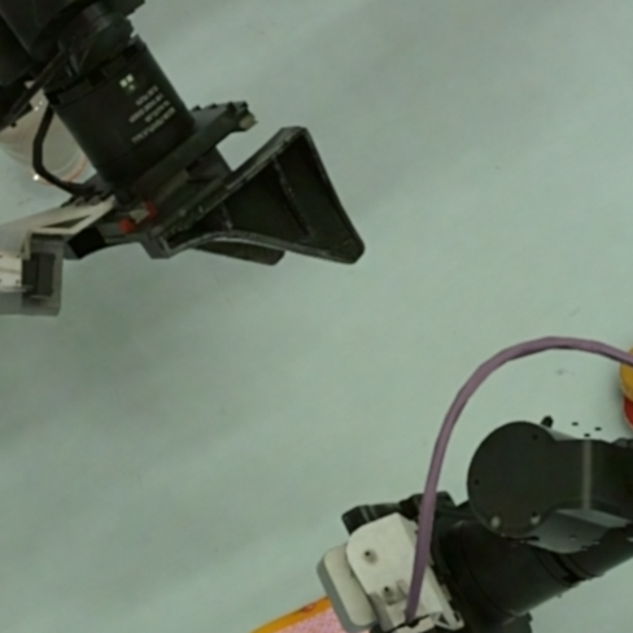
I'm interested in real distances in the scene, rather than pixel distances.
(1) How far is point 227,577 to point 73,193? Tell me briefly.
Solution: I'd say 0.31 metres.
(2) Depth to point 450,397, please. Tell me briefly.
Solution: 1.93 metres or so.
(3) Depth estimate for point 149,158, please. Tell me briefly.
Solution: Close to 1.70 metres.
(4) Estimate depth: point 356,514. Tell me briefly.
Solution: It's roughly 1.70 metres from the lens.
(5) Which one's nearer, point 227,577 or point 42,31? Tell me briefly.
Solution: The closer one is point 42,31.
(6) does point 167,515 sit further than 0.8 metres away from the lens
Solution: yes
